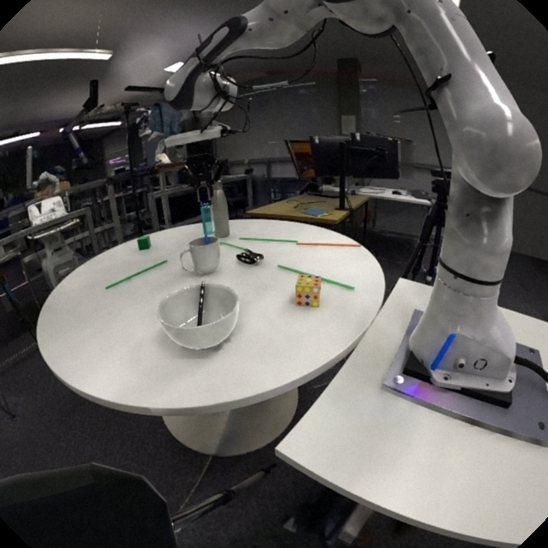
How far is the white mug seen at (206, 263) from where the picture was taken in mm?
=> 711
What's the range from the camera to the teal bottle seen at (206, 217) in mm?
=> 655
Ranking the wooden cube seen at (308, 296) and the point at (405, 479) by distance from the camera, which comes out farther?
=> wooden cube seen at (308, 296)
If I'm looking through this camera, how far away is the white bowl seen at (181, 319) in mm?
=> 487
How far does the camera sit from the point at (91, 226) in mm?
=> 1694
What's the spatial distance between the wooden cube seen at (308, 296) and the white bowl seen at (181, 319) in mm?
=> 278
